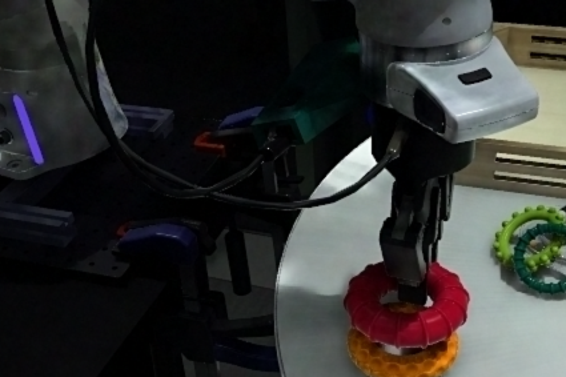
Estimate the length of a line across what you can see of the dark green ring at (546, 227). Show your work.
Real size ~ 6.2 cm
Opposite edges: (537, 291), (565, 225)
Size in the image = sqrt((565 - 537)**2 + (291 - 225)**2) = 72 px
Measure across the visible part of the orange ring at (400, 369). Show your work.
Real size ~ 8.2 cm
Opposite edges: (348, 354), (454, 359)
Size in the image = sqrt((454 - 348)**2 + (359 - 354)**2) = 106 px
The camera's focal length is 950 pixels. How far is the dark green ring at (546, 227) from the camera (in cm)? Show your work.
Distance from the camera = focal length * real size / size in the image = 950 * 6.2 / 72 = 81.8 cm
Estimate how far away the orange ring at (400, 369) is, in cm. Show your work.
Distance from the camera = focal length * real size / size in the image = 950 * 8.2 / 106 = 73.5 cm
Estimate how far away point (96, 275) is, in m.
0.90
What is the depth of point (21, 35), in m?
0.91
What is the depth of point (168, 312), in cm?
94.6
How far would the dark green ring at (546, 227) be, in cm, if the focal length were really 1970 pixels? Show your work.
Distance from the camera = focal length * real size / size in the image = 1970 * 6.2 / 72 = 169.6 cm
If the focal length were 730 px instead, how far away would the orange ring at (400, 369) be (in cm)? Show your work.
Distance from the camera = focal length * real size / size in the image = 730 * 8.2 / 106 = 56.5 cm
